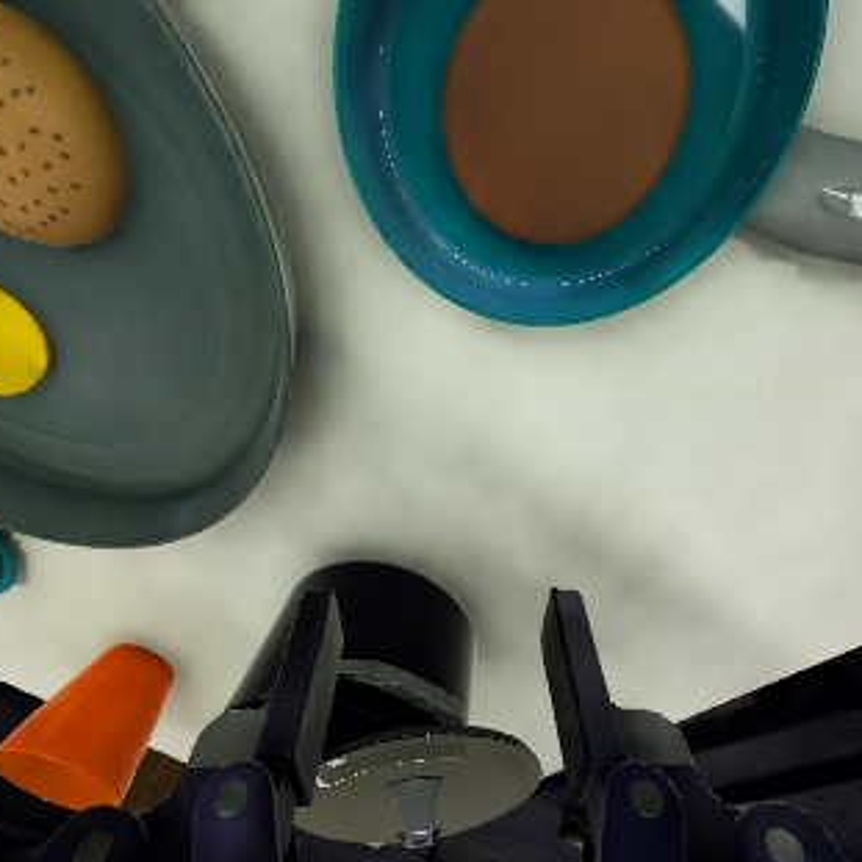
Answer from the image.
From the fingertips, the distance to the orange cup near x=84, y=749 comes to 29.4cm.
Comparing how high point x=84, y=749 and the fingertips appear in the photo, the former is lower.
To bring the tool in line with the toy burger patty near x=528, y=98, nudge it right.
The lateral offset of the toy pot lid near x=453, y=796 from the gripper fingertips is 0.4cm to the right.
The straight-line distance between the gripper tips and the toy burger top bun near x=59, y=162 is 17.1cm.
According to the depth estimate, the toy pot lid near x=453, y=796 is 20.6cm from the camera.
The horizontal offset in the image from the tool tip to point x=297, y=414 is 6.4cm to the left.
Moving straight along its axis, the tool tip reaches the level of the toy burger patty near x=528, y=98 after 7.7cm.
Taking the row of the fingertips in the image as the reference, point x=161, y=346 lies above it.
